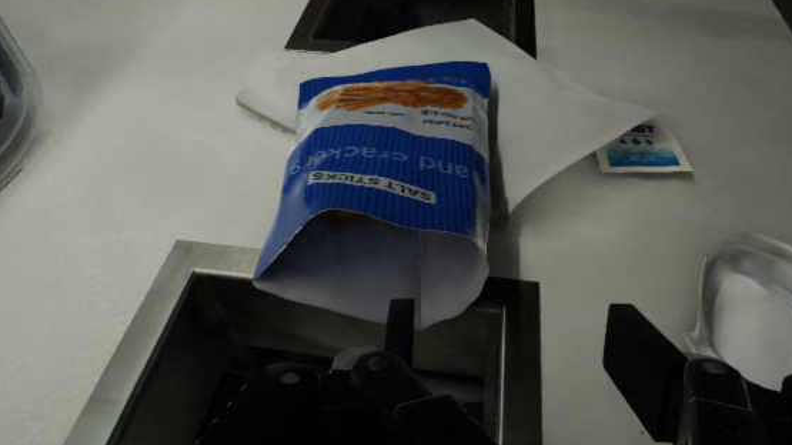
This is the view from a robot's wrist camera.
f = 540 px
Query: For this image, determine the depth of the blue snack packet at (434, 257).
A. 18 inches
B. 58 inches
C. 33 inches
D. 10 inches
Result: D
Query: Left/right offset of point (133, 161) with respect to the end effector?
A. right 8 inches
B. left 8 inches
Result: B
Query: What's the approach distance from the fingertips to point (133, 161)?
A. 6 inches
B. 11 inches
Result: A
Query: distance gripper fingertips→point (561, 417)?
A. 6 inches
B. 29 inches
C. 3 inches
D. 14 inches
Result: C
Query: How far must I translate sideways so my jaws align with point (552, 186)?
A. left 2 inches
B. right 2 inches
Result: B
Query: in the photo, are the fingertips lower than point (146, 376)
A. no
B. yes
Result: A
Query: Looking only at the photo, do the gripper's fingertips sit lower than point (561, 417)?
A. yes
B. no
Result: B
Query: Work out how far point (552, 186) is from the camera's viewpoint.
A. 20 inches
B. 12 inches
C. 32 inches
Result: B
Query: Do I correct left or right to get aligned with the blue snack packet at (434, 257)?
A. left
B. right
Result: A
